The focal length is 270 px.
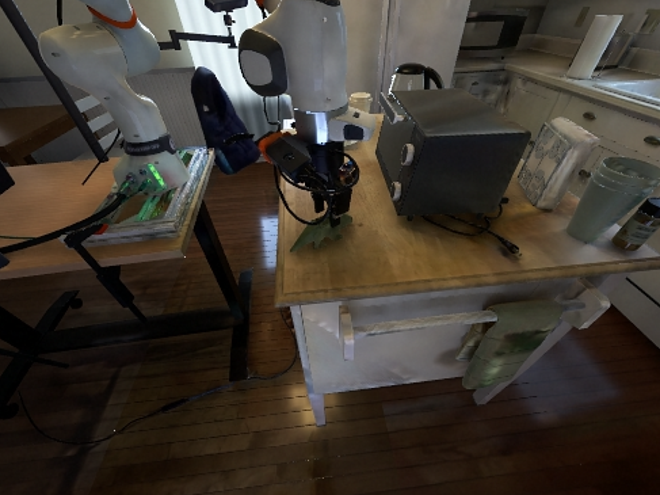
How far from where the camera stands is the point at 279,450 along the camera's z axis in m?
1.071

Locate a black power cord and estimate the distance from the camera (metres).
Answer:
(510,247), 0.554 metres

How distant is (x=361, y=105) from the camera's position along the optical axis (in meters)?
1.045

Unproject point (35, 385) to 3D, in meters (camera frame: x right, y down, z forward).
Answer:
(-1.401, 0.658, 1.262)

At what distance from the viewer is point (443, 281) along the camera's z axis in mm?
523

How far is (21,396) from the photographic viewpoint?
122.2 centimetres

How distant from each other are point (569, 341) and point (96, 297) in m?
2.660

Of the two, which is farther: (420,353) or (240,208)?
(240,208)

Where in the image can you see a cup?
(587, 214)

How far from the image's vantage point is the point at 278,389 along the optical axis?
1.235 m

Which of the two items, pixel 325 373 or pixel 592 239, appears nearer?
pixel 592 239

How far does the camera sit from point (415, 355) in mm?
761

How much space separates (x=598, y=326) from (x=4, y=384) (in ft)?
9.285

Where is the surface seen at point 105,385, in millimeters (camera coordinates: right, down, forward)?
(-1064, 652, 1258)

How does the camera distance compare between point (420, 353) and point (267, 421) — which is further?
point (267, 421)

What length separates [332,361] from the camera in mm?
724

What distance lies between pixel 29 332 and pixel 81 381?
1.102ft

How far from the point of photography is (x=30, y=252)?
2.193 ft

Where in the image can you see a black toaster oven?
(454, 144)

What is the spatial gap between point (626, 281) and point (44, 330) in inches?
116.32
